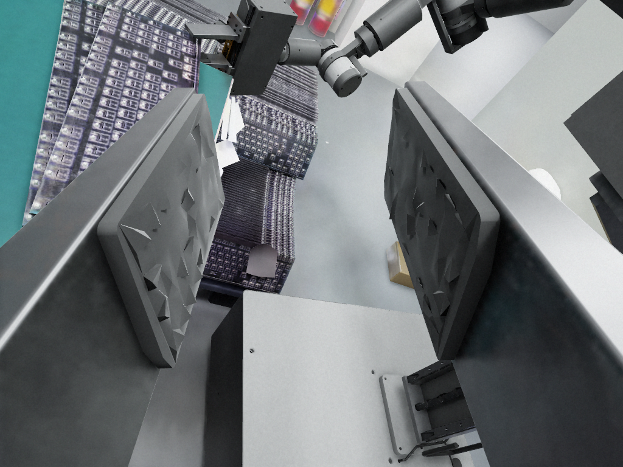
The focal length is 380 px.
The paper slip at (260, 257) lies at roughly 102.9 cm from the camera.
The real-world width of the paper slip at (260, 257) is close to 7.5 cm.
